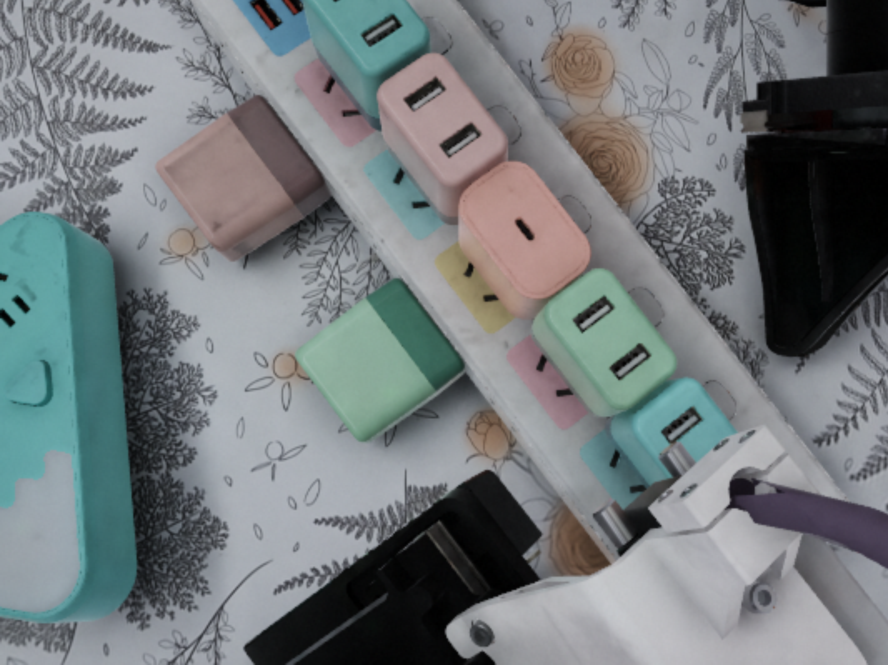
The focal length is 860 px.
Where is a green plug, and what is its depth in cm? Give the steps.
Location: (404, 347)
Endpoints: (327, 401), (433, 321)
Size in the image = √((433 − 327)² + (401 − 321)²) = 133 px
True size ≈ 4.5 cm
Depth = focal length × true size ÷ size in the image = 860 × 4.5 ÷ 133 = 29.1 cm
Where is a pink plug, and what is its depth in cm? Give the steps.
Location: (219, 184)
Endpoints: (191, 218), (296, 140)
Size in the image = √((296 − 191)² + (218 − 140)²) = 131 px
True size ≈ 4.5 cm
Depth = focal length × true size ÷ size in the image = 860 × 4.5 ÷ 131 = 29.5 cm
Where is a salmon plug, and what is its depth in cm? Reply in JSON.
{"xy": [520, 239], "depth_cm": 26.4}
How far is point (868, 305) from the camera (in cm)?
34.7
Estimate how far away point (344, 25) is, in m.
0.264
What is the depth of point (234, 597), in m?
0.310
